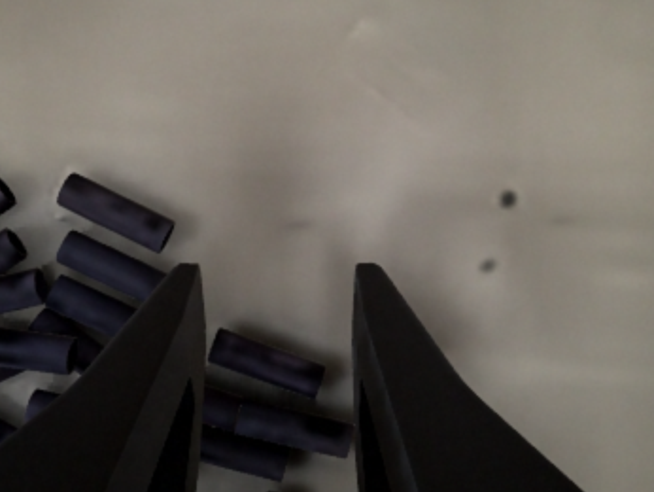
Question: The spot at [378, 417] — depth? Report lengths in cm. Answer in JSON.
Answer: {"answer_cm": 8.8}

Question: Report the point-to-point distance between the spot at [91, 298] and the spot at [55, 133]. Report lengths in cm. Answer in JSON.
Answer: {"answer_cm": 3.2}

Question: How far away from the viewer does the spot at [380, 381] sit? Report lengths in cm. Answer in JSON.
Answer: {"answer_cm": 8.6}

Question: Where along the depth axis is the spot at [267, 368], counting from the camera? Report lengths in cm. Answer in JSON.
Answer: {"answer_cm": 15.4}

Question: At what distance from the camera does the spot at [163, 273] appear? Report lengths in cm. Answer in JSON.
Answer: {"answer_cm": 15.5}

